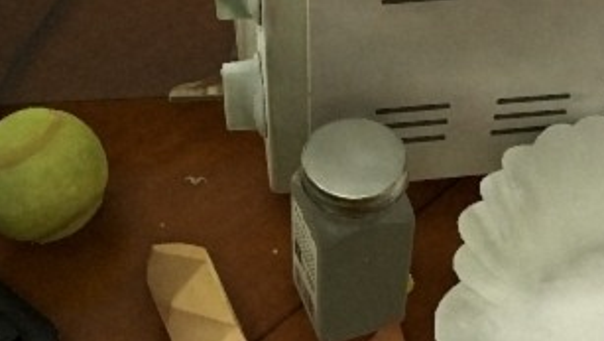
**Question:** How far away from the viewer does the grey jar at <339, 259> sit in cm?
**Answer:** 50.5 cm

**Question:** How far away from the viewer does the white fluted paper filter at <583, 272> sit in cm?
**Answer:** 58.1 cm

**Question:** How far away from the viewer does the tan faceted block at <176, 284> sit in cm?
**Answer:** 55.1 cm

